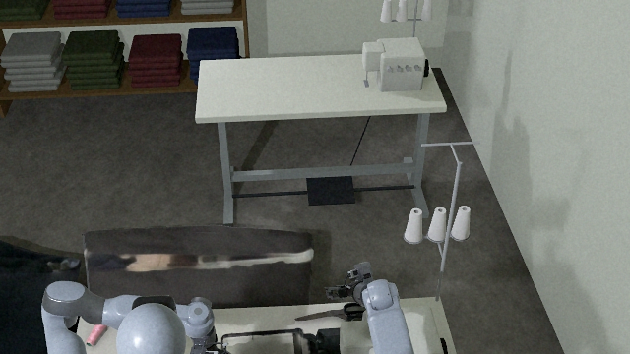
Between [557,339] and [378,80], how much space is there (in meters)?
1.487

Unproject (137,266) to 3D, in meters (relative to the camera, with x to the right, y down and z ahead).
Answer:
(-0.819, 0.415, 3.230)

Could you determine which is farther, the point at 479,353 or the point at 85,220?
the point at 85,220

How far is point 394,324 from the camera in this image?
5.879 feet

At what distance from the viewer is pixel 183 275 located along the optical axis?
3188mm

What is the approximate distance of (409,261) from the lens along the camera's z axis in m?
3.609

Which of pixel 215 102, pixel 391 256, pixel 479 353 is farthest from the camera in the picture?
pixel 391 256

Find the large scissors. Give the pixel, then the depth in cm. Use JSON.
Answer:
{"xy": [349, 316], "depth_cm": 234.0}

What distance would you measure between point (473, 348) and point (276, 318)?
122.9 centimetres

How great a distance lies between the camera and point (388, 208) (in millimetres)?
3921

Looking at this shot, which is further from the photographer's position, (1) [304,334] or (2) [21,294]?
(2) [21,294]

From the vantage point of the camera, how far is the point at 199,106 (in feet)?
10.981

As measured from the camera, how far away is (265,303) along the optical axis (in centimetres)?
314.3

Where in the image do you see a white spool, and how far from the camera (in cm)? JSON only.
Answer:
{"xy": [459, 230], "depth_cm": 233.2}

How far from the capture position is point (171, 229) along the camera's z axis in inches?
135.53

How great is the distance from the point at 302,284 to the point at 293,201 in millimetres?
853

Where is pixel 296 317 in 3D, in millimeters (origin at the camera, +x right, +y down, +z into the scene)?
(-61, 471, 2356)

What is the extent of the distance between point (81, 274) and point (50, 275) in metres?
0.355

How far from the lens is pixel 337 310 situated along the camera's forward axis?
2.364 meters
